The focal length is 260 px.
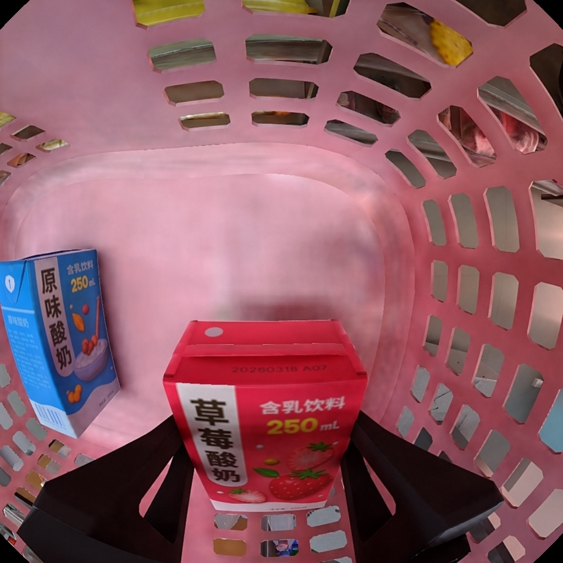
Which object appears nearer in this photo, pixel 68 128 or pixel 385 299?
pixel 68 128

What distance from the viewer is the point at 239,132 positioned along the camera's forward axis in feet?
0.36

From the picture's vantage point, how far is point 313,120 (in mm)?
98

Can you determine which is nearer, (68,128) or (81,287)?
(68,128)

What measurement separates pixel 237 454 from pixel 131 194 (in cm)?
15.2

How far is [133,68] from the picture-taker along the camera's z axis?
0.06 meters

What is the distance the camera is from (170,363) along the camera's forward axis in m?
0.07

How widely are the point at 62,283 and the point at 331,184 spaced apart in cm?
16.4

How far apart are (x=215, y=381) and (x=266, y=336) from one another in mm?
29

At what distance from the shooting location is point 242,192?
140mm

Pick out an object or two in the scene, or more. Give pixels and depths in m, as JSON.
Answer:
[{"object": "red drink carton", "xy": [224, 386], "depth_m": 0.069}, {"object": "blue drink carton", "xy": [49, 368], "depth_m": 0.094}]

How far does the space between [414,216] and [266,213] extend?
82 millimetres

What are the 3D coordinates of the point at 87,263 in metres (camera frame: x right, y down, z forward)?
(-0.123, -0.012, 0.132)

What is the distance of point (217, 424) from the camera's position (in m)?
0.07

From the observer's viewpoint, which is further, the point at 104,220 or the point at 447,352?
the point at 104,220

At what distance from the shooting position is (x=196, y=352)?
8.1cm

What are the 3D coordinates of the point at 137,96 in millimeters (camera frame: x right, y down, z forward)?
(-56, -71, 72)

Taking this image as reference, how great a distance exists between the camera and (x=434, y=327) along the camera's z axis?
0.68 m
